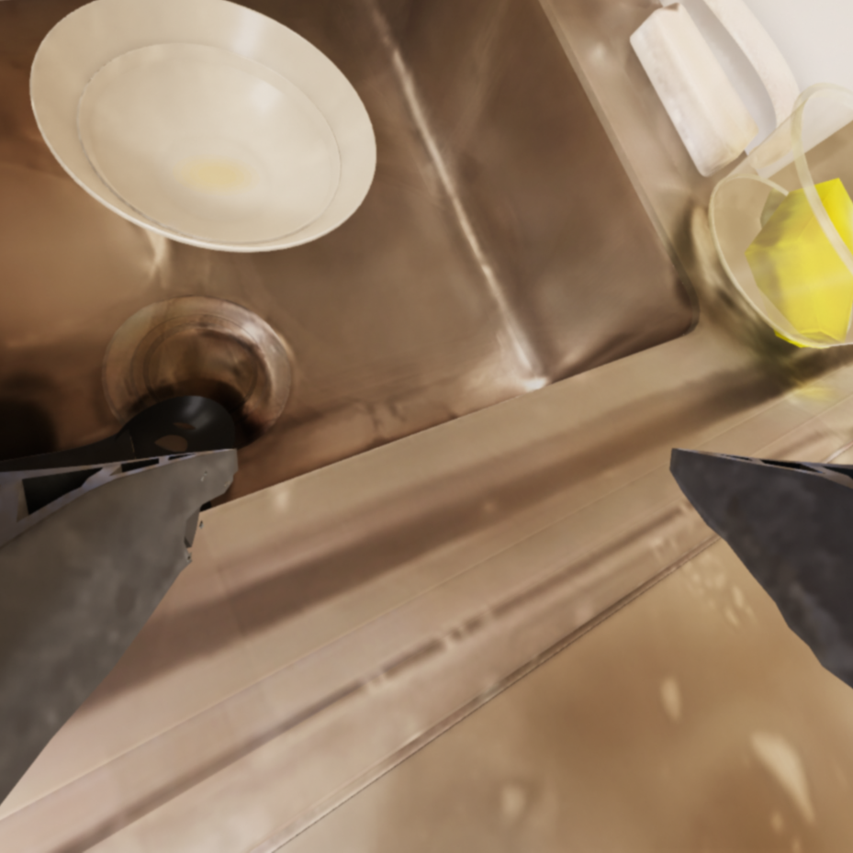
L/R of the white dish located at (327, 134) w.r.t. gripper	left
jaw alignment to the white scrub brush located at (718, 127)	right: 7 inches, up: 5 inches
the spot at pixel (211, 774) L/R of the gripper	left
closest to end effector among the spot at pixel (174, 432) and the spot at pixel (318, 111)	the spot at pixel (174, 432)
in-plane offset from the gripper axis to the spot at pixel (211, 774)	left: 2 inches, down: 4 inches
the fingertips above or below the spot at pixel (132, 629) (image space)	above
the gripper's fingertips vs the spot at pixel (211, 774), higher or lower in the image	higher
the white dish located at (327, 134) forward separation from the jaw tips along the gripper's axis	12 inches
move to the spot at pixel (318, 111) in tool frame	left: 3 inches, up: 5 inches, forward: 12 inches
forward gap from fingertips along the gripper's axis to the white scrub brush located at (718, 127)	11 inches
